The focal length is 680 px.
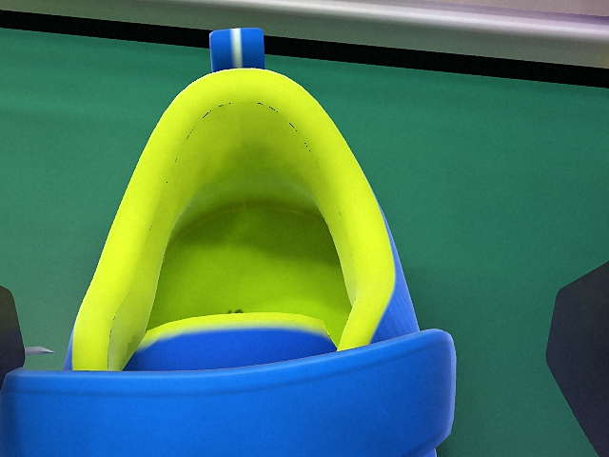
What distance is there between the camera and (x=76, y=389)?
7.4 centimetres

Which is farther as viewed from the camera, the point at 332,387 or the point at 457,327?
the point at 457,327

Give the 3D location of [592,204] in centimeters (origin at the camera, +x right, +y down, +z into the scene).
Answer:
(8.2, -0.7, 19.2)

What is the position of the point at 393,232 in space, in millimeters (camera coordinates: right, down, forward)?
(25, 1, 186)

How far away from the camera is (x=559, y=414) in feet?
0.507

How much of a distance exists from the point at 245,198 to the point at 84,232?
0.188 feet

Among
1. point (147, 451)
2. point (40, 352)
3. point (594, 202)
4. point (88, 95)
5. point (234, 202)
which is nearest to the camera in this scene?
point (147, 451)

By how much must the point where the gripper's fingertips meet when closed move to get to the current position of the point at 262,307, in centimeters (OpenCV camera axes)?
(-0.7, 0.4, 5.4)

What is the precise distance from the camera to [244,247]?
0.154m

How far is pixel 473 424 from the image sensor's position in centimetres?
15.3

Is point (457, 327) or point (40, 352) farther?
point (457, 327)

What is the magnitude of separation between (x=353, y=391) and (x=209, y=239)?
0.280 feet

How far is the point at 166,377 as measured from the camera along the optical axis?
0.073 m

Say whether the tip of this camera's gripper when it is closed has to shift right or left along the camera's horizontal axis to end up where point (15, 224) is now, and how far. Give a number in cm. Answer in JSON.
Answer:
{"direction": "left", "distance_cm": 7.8}

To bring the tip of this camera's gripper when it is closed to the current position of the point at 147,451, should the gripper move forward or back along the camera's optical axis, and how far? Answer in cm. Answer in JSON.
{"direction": "back", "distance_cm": 2.2}

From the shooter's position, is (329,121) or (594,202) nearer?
(329,121)

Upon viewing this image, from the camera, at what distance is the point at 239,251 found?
154 mm

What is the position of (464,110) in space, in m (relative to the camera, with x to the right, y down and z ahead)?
(0.051, -0.037, 0.216)

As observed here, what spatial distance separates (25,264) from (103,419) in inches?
4.77

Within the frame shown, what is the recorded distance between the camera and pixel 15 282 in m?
0.177

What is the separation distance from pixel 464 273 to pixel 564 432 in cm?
4.6

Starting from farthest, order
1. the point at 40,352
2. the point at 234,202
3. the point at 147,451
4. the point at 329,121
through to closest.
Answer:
the point at 234,202 → the point at 329,121 → the point at 40,352 → the point at 147,451

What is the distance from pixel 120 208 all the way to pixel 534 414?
10.2 centimetres

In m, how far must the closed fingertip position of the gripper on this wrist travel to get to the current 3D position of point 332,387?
0.019

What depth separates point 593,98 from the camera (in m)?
0.219

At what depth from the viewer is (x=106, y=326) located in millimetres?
97

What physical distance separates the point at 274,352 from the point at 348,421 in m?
0.031
